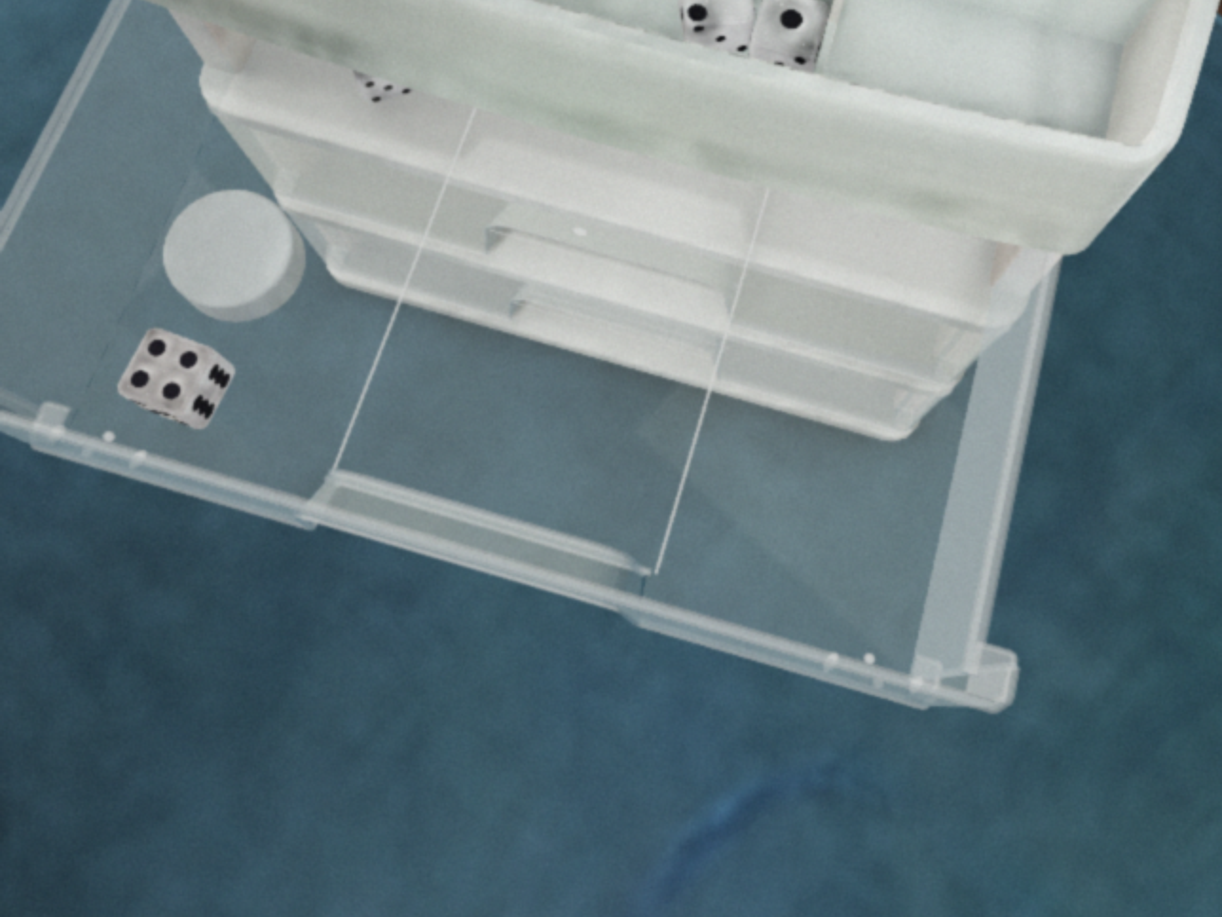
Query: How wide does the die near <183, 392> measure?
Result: 2.1 cm
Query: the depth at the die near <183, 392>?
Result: 25.8 cm
